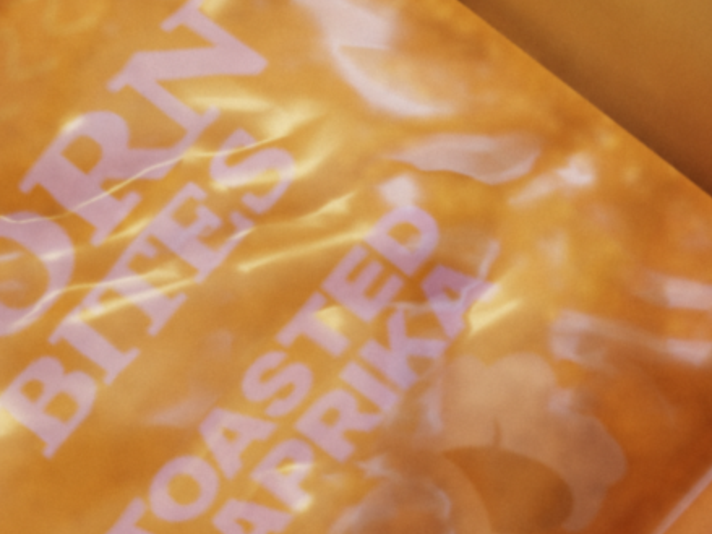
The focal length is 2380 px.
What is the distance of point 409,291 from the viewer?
340mm

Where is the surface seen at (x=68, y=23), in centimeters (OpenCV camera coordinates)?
(-4.2, -3.6, 35.1)

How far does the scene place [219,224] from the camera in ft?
1.121

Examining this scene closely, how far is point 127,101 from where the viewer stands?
345mm

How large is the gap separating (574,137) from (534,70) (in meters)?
0.013

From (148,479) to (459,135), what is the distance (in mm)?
67

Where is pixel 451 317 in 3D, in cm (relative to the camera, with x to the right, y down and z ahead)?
(1.4, 0.7, 34.1)

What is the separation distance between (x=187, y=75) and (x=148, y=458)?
0.056m

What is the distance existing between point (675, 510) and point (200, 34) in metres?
0.099

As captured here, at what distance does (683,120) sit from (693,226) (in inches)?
1.08

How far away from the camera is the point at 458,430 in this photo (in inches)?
13.31

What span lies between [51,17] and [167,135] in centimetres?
2.7

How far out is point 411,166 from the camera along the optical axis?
0.343 metres

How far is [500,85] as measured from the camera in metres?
0.352

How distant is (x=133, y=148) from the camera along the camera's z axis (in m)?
0.344

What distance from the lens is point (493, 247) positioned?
1.128ft

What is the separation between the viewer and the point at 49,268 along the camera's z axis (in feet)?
1.114

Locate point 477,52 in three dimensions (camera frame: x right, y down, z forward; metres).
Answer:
(0.018, -0.032, 0.355)
